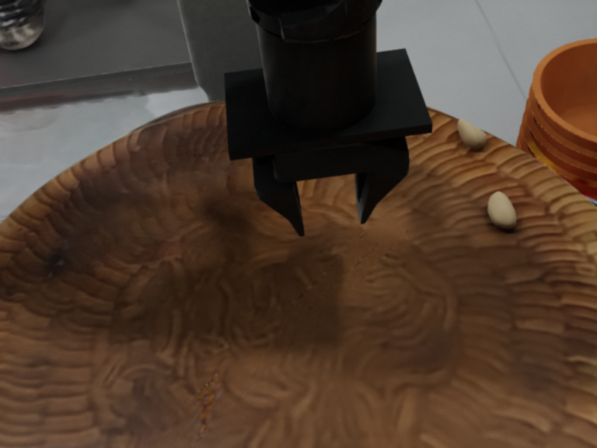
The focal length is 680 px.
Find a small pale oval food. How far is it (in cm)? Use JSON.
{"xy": [497, 201], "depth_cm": 46.3}
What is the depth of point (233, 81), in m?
0.371
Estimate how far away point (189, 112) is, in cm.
57.8
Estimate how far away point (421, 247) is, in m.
0.461
